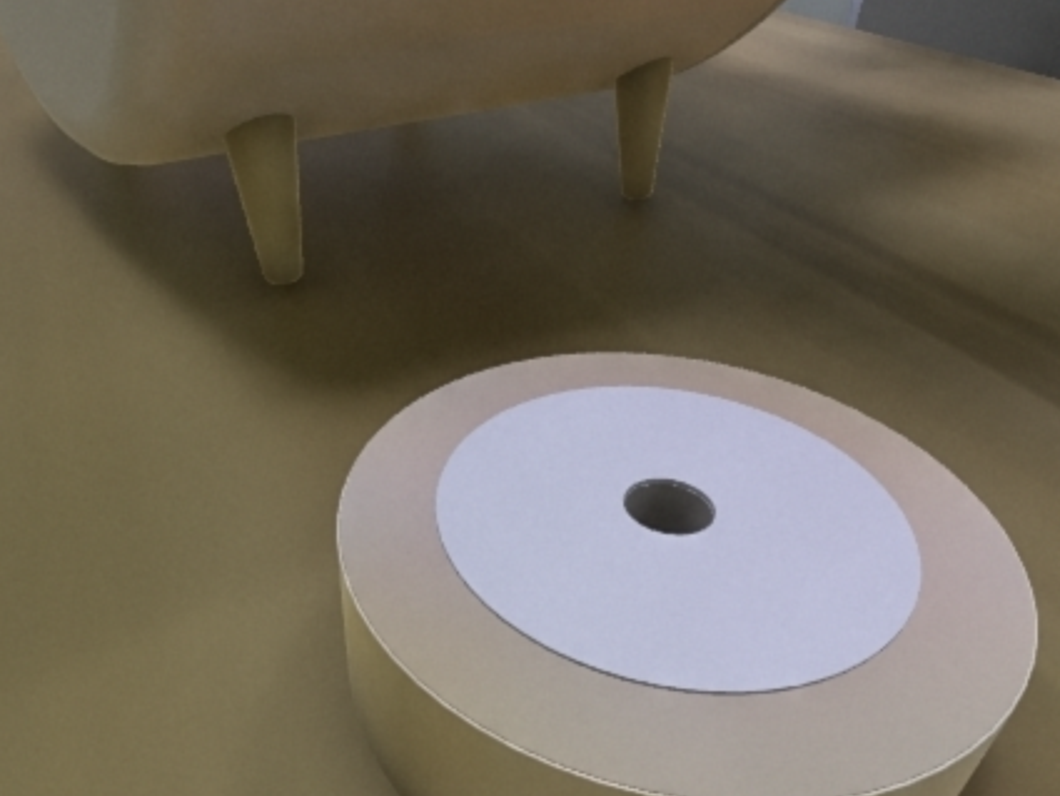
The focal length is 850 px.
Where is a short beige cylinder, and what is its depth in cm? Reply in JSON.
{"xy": [707, 749], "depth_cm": 7.4}
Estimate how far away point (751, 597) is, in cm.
8.9
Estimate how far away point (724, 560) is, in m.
0.093
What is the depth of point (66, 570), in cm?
12.4
